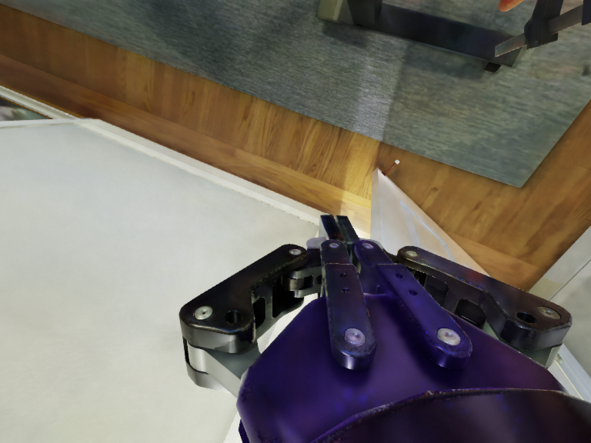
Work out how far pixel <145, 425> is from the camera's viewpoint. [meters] 0.419
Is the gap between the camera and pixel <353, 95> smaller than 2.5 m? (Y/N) Y.
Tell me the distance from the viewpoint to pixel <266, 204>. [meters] 1.218
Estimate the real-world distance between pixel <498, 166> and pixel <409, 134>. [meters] 0.358
